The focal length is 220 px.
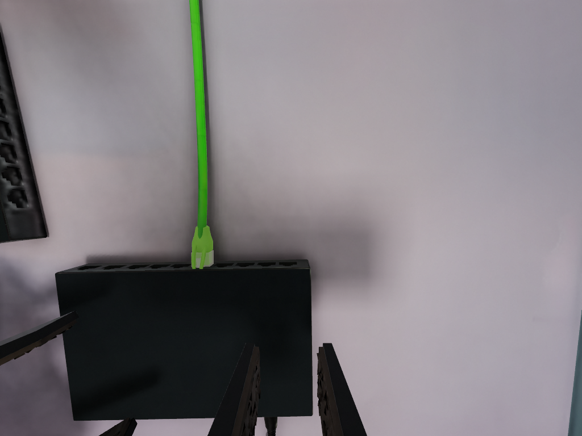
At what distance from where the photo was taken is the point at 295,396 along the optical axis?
0.146 meters

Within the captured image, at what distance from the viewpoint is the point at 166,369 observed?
0.473 ft

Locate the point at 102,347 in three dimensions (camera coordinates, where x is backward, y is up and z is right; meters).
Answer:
(-0.142, -0.082, -0.119)

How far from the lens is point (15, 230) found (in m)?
0.142

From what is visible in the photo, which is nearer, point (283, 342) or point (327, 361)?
point (327, 361)

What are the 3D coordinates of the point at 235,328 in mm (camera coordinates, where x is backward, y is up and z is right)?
(-142, -70, -35)

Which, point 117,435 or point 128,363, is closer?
point 117,435

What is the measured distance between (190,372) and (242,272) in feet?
0.244

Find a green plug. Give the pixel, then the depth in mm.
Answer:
[203,252], 140 mm

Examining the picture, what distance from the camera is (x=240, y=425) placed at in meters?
0.065

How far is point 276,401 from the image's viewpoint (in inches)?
5.77

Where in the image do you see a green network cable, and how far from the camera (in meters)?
(202, 184), 0.142 meters

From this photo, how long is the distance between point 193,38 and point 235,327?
180mm

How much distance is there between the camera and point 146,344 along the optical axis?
0.142 m

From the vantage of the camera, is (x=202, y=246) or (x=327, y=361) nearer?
(x=327, y=361)

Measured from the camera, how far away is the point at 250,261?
157 millimetres

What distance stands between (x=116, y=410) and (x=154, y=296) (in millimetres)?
82

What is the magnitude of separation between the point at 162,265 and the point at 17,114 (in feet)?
0.454

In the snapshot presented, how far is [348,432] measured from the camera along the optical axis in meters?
0.063
